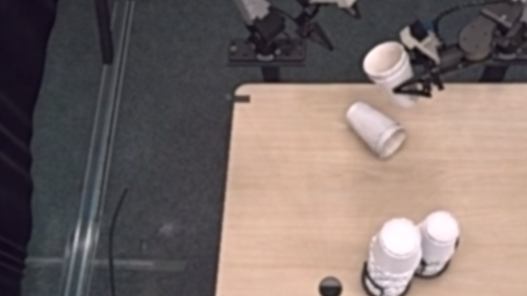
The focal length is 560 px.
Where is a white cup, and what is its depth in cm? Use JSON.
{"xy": [369, 125], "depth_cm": 129.6}
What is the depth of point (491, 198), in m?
1.282
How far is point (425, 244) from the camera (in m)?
1.058
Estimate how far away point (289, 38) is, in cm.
144.4
